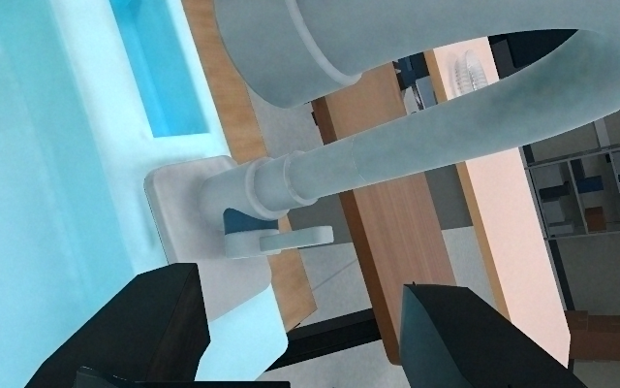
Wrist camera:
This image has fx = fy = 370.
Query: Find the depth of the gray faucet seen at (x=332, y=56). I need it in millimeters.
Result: 44
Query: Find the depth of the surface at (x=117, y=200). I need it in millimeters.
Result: 159
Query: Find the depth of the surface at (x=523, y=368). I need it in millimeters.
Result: 59
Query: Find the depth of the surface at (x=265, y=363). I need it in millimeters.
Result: 200
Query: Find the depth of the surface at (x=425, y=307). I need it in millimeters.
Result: 76
